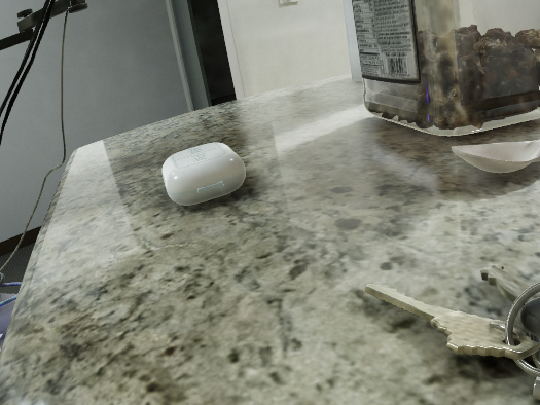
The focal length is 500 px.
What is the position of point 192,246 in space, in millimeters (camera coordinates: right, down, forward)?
(-34, 19, 219)

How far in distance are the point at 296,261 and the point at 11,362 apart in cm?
11.5

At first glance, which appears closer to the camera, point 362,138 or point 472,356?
point 472,356

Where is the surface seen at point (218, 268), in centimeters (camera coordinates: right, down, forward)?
(-2.0, 2.5, 19.3)

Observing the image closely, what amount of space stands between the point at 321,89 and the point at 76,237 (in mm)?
360

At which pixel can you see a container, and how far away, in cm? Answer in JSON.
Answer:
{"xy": [443, 33], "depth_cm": 26.3}

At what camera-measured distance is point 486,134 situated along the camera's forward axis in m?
0.289

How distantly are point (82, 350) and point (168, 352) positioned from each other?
0.036 m

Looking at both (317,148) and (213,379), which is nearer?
(213,379)

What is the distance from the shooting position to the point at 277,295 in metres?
0.165

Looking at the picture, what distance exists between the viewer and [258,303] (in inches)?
6.40

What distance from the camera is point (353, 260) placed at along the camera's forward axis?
0.575ft

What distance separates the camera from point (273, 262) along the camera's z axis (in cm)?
18.8

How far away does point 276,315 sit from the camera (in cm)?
15.4

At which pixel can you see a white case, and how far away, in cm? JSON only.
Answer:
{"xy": [225, 176], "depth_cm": 26.0}

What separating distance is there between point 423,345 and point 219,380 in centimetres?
5.6

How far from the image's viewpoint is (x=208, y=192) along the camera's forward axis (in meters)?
0.261

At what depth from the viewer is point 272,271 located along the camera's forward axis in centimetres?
18.1
